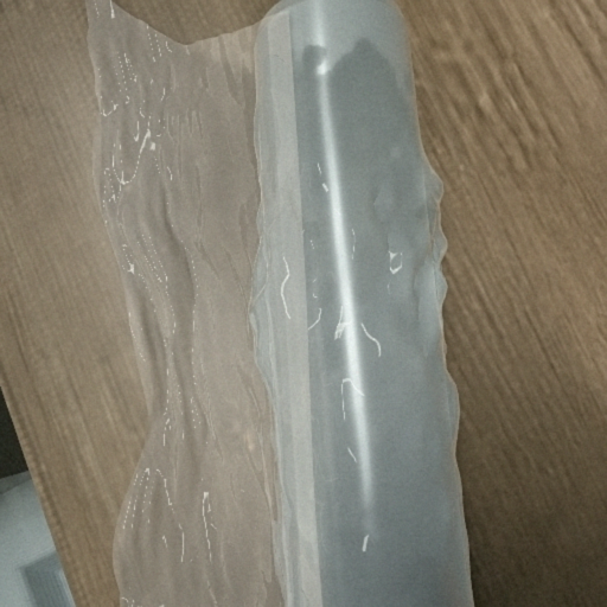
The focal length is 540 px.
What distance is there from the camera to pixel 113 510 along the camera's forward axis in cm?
15.9

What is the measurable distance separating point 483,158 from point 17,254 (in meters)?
0.151

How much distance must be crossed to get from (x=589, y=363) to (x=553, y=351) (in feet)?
0.035

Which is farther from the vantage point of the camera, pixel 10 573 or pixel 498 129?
pixel 10 573

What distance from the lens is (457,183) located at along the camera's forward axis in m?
0.167

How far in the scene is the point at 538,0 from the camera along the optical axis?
6.86 inches

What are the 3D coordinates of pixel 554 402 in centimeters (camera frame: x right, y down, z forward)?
(7.3, 2.9, 15.6)

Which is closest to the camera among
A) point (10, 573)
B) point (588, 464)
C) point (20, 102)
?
point (588, 464)

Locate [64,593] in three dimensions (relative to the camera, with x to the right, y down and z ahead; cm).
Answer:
(-29.2, 35.4, 65.8)

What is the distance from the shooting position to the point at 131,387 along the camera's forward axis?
0.164 meters

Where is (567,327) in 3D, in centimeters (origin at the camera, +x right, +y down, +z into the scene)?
(7.8, 0.7, 15.9)

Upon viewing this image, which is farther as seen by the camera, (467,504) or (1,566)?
(1,566)

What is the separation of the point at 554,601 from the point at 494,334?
75 millimetres

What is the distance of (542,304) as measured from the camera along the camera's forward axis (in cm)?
16.0

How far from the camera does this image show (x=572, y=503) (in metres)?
0.152

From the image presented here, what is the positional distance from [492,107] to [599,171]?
1.49 inches

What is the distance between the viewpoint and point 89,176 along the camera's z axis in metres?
0.175

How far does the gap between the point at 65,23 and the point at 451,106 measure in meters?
0.133

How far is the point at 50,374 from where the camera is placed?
0.166 m

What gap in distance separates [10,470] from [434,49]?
542 mm

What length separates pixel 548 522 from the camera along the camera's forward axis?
151mm

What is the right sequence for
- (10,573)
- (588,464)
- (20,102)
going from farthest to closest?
(10,573) → (20,102) → (588,464)

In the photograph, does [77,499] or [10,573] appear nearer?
[77,499]
